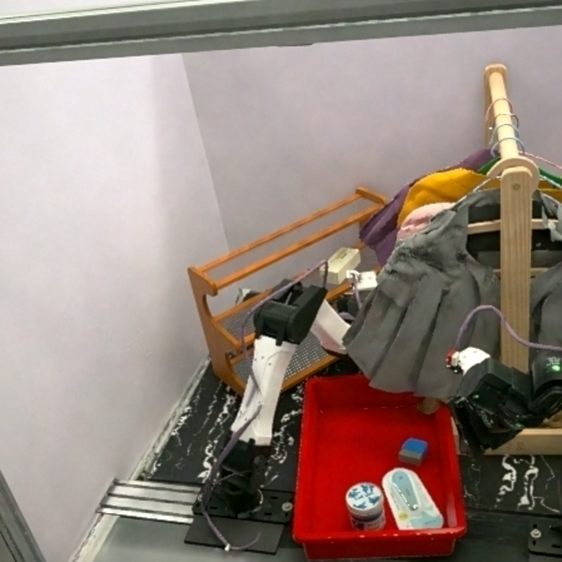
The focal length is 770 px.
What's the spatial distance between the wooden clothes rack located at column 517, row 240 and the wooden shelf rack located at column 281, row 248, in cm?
62 centimetres.

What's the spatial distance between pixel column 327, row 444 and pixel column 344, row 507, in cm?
17 centimetres.

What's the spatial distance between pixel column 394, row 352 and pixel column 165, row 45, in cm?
88 centimetres.

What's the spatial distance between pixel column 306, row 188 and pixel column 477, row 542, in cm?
97 centimetres.

